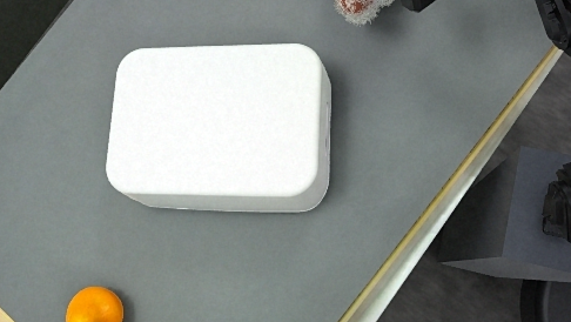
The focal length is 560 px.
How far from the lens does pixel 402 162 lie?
0.73 m

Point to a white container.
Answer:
[161, 136]

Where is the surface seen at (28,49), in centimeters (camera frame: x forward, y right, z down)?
(173.9, -82.1, -35.5)

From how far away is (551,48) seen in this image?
0.73 meters

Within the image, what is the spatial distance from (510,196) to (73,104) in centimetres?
62.2

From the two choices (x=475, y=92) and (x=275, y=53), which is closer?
(x=275, y=53)

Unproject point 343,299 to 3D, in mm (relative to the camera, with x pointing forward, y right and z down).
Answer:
(709, 73, 173)

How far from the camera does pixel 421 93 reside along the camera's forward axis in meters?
0.74

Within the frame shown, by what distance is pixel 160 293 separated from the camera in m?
0.75

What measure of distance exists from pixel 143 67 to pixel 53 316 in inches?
14.49

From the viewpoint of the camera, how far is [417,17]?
0.76m

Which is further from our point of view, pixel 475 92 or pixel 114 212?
pixel 114 212

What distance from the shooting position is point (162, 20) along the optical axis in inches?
32.40

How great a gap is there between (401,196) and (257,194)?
19.0cm

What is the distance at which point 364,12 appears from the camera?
2.199 ft

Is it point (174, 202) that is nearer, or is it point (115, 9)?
point (174, 202)

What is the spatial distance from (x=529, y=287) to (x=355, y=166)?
2.428ft

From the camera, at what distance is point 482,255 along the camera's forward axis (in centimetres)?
82.3
